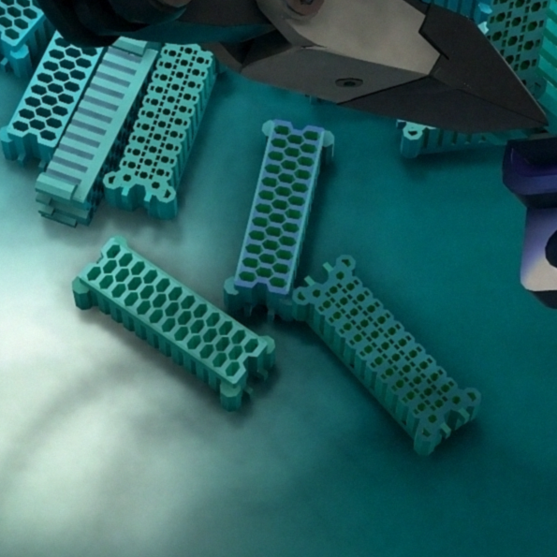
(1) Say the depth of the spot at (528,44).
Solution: 12.0 inches
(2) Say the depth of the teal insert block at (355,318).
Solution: 17.3 inches
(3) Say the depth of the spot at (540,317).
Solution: 17.9 inches
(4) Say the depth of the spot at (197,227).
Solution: 18.3 inches
